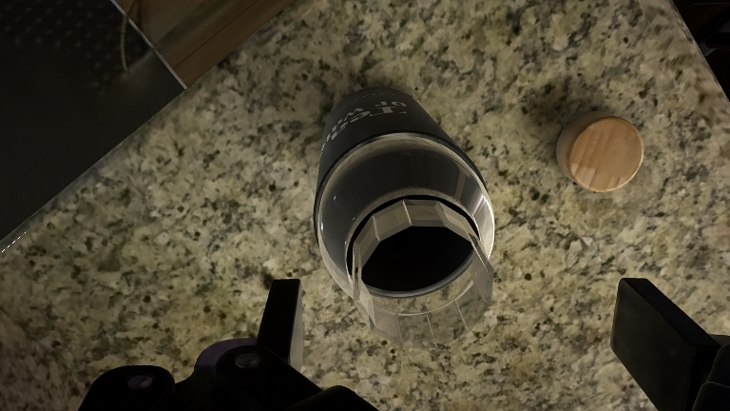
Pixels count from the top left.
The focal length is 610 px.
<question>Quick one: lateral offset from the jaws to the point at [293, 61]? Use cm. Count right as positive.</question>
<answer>-6.2</answer>
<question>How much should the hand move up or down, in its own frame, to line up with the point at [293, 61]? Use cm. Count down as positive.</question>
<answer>-4.7</answer>
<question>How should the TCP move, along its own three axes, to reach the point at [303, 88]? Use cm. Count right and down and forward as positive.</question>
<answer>(-5.5, -3.0, 23.8)</answer>
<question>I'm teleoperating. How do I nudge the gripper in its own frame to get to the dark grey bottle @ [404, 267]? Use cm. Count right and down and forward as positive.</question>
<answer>(-0.2, 3.7, 10.3)</answer>
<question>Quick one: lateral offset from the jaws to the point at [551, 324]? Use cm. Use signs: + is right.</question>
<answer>12.1</answer>
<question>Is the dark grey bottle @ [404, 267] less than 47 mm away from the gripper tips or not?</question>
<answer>No.</answer>
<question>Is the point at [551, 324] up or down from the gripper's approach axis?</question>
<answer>down</answer>
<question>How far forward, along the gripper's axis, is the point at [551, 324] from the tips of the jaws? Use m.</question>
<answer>0.239</answer>
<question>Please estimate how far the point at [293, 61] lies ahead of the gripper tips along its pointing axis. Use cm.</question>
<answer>23.8</answer>
